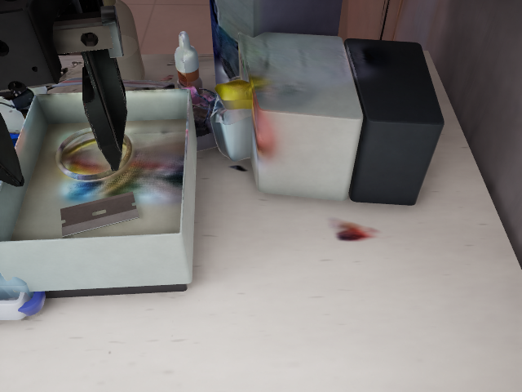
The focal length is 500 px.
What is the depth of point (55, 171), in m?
0.288
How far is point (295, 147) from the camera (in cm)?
29.0
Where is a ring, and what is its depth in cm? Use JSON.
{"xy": [58, 153], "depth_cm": 29.3}
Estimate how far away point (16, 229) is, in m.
0.261
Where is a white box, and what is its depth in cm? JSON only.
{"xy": [300, 159], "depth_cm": 29.7}
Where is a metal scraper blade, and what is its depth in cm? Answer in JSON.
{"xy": [121, 211], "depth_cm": 26.6}
